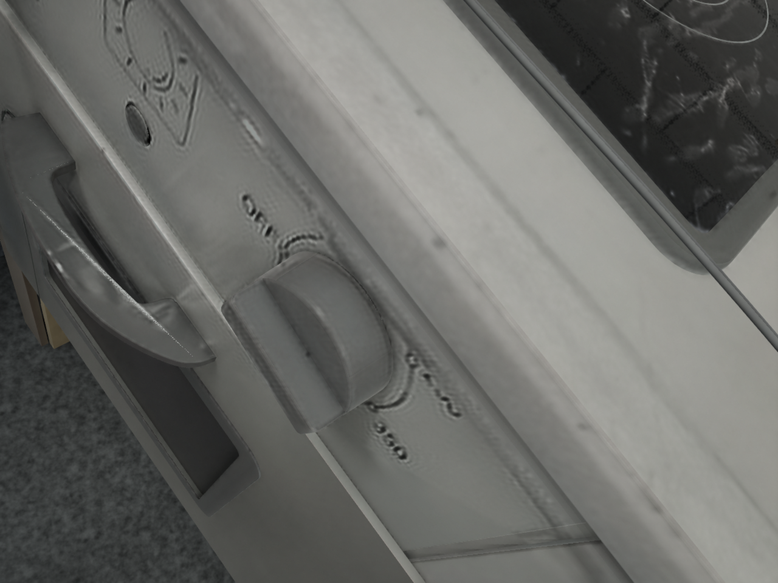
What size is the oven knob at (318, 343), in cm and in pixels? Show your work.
Actual size ≈ 3.9 cm
Edge pixels: (272, 269), (358, 405)
Size in the image = √((358 - 272)² + (405 - 269)²) = 161 px
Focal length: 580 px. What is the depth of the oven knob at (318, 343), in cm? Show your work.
Depth = focal length × actual size / size in the image = 580 × 3.9 / 161 = 14.0 cm
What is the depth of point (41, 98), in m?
0.230
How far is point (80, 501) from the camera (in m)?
0.606
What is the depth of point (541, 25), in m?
0.132
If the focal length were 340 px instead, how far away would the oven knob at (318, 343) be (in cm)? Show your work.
Depth = focal length × actual size / size in the image = 340 × 3.9 / 161 = 8.2 cm
